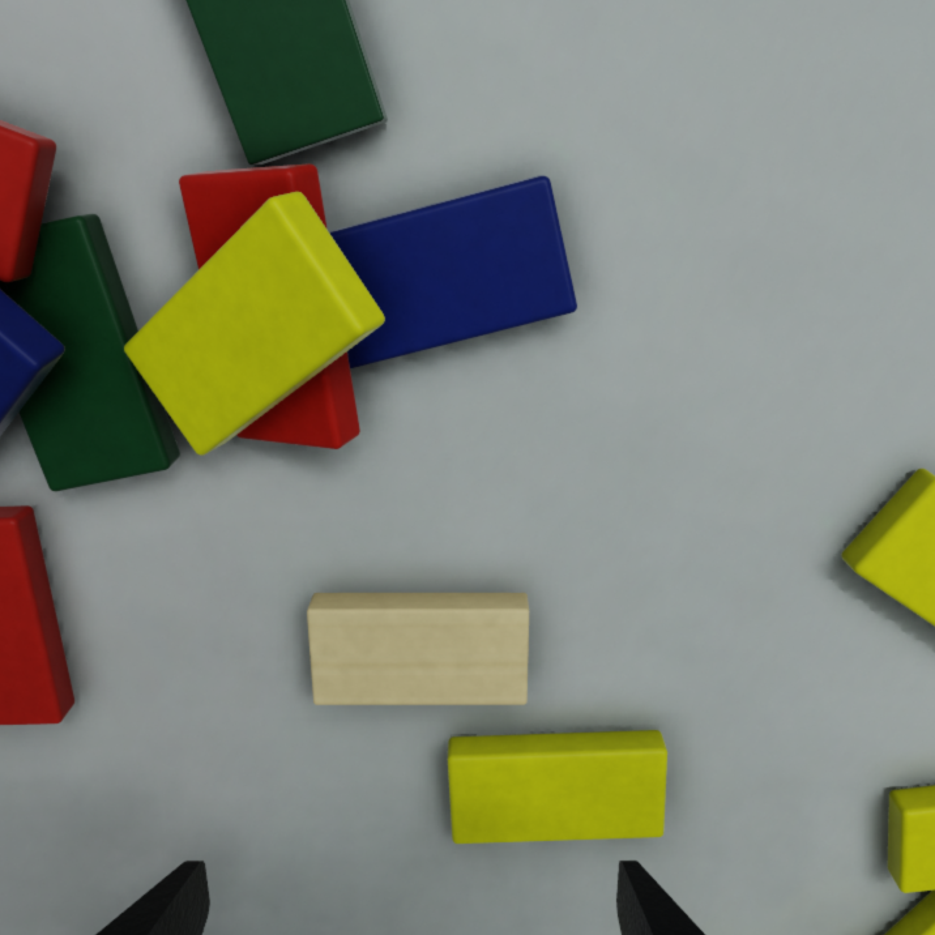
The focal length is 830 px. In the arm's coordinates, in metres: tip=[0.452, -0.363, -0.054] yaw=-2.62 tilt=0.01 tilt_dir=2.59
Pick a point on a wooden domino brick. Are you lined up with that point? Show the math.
Wooden domino brick: pixel (428, 628)
Spot straight below the gripper: (426, 715)
Gap right in the image ≈ 0.001 m
Gap up in the image ≈ 0.025 m
Image right, in the arm's axes = (cos(yaw), sin(yaw)) = (cos(-2.62), sin(-2.62)) = (-0.867, -0.498)
Image up, in the arm's axes = (-sin(yaw), cos(yaw)) = (0.498, -0.867)
Move = gap right × image right + gap up × image up = 0.001 × (-0.867, -0.498) + 0.025 × (0.498, -0.867) = (0.012, -0.022) m
Target = tip + move = (0.452, -0.363) + (0.012, -0.022) = (0.464, -0.385) m
Length of the move = √(0.012² + (-0.022)²) = 0.025 m
Lined up (within 0.02 m)? 0.025 ≥ 0.02, so no
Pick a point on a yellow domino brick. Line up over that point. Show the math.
Yellow domino brick: pixel (255, 320)
Spot straight below the gripper: (426, 715)
Gap right in the image ≈ -0.022 m
Gap up in the image ≈ 0.083 m
Image right, in the arm's axes = (cos(yaw), sin(yaw)) = (cos(-2.62), sin(-2.62)) = (-0.867, -0.498)
Image up, in the arm's axes = (-sin(yaw), cos(yaw)) = (0.498, -0.867)
Move = gap right × image right + gap up × image up = -0.022 × (-0.867, -0.498) + 0.083 × (0.498, -0.867) = (0.060, -0.061) m
Target = tip + move = (0.452, -0.363) + (0.060, -0.061) = (0.512, -0.424) m
Length of the move = √(0.060² + (-0.061)²) = 0.086 m
Already lined up (within 0.02 m)? 0.086 ≥ 0.02, so no
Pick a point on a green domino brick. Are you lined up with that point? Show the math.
Green domino brick: pixel (270, 82)
Spot straight below the gripper: (426, 715)
Gap right in the image ≈ -0.019 m
Gap up in the image ≈ 0.115 m
Image right, in the arm's axes = (cos(yaw), sin(yaw)) = (cos(-2.62), sin(-2.62)) = (-0.867, -0.498)
Image up, in the arm's axes = (-sin(yaw), cos(yaw)) = (0.498, -0.867)
Move = gap right × image right + gap up × image up = -0.019 × (-0.867, -0.498) + 0.115 × (0.498, -0.867) = (0.074, -0.090) m
Target = tip + move = (0.452, -0.363) + (0.074, -0.090) = (0.526, -0.453) m
Length of the move = √(0.074² + (-0.090)²) = 0.117 m
Lined up (within 0.02 m)? 0.117 ≥ 0.02, so no
